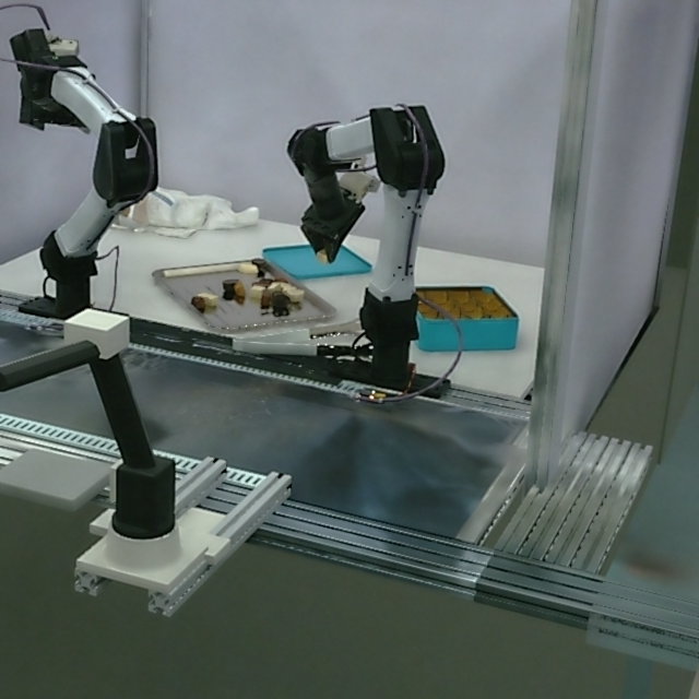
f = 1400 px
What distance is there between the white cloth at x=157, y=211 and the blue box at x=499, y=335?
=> 0.94 m.
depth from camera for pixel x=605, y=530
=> 1.91 m.
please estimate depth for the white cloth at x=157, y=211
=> 3.08 m.
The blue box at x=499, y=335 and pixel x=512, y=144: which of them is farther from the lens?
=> Pixel x=512, y=144.
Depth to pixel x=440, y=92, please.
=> 2.99 m.
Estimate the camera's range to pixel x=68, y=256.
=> 2.47 m.
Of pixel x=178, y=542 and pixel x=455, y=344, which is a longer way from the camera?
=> Pixel x=455, y=344.
